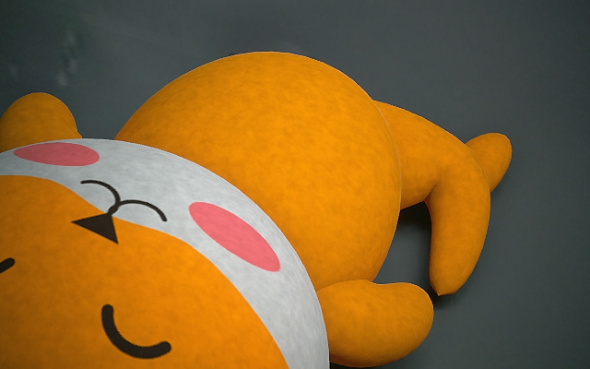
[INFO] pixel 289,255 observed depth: 467 mm
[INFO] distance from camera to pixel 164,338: 426 mm
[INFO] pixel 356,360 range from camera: 500 mm
